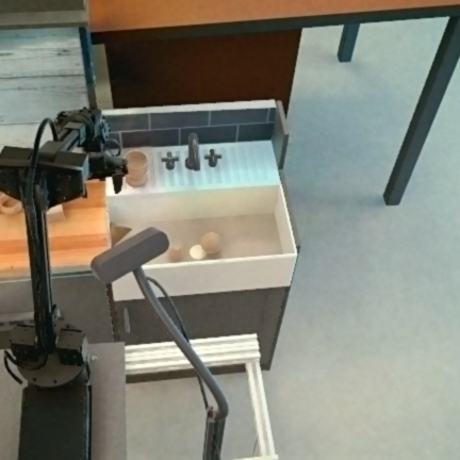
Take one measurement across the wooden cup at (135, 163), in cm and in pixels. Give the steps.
Physical span ≈ 7.1 cm
Edge pixels: (134, 150), (139, 187)
Apparent span = √((139 - 134)² + (187 - 150)²) = 37 px
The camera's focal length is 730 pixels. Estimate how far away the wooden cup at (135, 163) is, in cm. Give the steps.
Depth = focal length × physical span / apparent span = 730 × 7.1 / 37 = 140.1 cm
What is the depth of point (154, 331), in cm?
153.5
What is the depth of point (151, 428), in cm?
167.6
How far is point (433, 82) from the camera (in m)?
1.710
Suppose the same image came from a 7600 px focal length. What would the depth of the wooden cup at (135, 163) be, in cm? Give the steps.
Depth = focal length × physical span / apparent span = 7600 × 7.1 / 37 = 1458.4 cm
